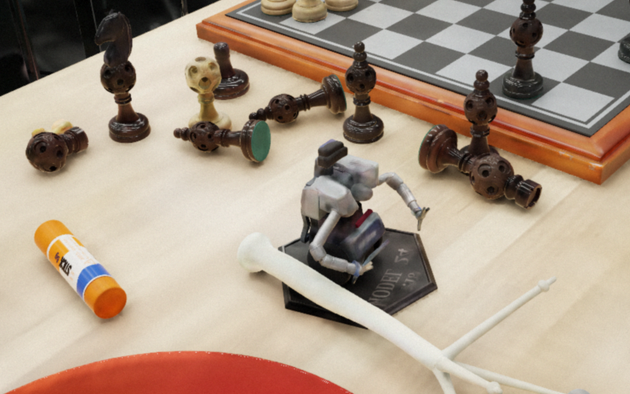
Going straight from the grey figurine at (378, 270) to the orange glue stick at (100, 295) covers 149 millimeters.
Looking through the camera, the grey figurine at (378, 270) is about 491 millimeters away.
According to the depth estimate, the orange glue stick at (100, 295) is 465 millimeters from the camera.
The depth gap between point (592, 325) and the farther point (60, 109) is 228 millimeters.
